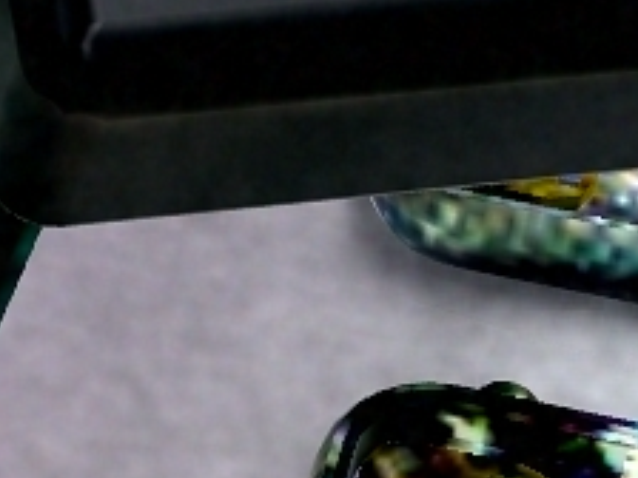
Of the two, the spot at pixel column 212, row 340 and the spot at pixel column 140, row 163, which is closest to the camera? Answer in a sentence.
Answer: Between the spot at pixel column 212, row 340 and the spot at pixel column 140, row 163, the one closer to the camera is the spot at pixel column 140, row 163.
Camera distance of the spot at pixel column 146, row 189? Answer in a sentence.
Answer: The distance from the camera to the spot at pixel column 146, row 189 is 25.1 cm.
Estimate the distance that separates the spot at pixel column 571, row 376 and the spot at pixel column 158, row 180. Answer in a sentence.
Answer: Going straight from the spot at pixel column 571, row 376 to the spot at pixel column 158, row 180 covers 19.2 cm.
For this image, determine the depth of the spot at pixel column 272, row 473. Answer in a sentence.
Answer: The range from the camera to the spot at pixel column 272, row 473 is 42.6 cm.
